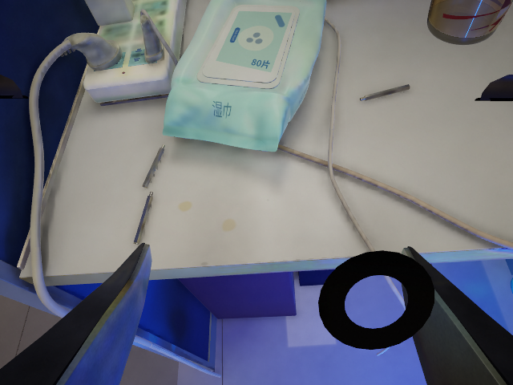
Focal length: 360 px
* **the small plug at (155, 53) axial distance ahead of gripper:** 290 millimetres
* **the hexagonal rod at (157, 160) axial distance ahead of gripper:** 199 millimetres
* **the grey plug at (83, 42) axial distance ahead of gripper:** 284 millimetres
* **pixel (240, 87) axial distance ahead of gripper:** 225 millimetres
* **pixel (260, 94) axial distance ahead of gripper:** 207 millimetres
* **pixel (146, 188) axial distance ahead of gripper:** 173 millimetres
